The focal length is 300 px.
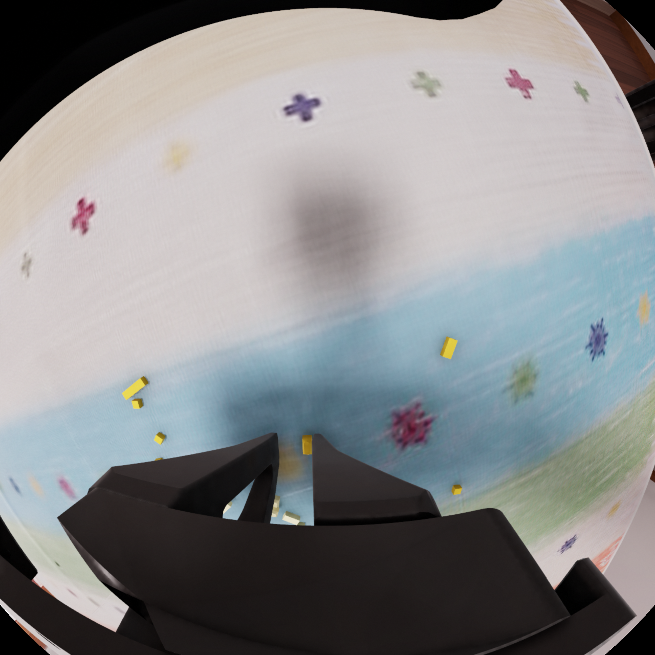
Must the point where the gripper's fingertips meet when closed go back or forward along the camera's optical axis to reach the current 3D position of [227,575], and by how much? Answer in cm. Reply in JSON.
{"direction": "back", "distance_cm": 8.6}

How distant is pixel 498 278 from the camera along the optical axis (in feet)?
0.366

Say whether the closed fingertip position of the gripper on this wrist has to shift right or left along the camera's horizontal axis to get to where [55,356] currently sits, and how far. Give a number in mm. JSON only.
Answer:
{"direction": "left", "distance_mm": 142}

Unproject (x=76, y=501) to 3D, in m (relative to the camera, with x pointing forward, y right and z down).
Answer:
(0.135, -0.186, 0.129)

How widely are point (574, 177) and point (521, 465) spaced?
0.159 metres

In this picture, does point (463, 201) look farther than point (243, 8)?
Yes

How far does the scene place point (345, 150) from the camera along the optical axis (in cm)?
10.4

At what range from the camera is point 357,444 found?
12.3 cm

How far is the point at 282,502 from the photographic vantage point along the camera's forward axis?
5.07 inches

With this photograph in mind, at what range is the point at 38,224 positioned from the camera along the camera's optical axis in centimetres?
10.5

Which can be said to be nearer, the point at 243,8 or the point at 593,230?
the point at 243,8

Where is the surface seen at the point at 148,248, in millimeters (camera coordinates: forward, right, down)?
(109, -78, -34)

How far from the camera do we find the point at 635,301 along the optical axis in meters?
0.113

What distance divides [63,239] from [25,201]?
58 mm

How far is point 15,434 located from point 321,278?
0.875 feet

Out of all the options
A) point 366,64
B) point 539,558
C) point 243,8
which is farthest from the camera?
point 539,558

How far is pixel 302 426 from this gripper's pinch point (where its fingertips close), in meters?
0.011

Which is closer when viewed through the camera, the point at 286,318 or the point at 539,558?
the point at 286,318

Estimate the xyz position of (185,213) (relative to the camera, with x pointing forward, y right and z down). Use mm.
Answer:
(107, -59, -48)

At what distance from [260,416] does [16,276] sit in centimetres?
18.0

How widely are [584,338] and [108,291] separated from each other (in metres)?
0.241

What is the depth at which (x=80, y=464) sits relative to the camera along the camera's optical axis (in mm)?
129

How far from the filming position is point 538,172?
10.3 cm

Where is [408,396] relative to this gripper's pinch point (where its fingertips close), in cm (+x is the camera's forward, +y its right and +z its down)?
(0.7, 4.7, -1.9)

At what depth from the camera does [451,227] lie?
108 mm

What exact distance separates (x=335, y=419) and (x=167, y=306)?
3.41 inches

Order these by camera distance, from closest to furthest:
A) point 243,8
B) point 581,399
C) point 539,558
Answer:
point 243,8 → point 581,399 → point 539,558
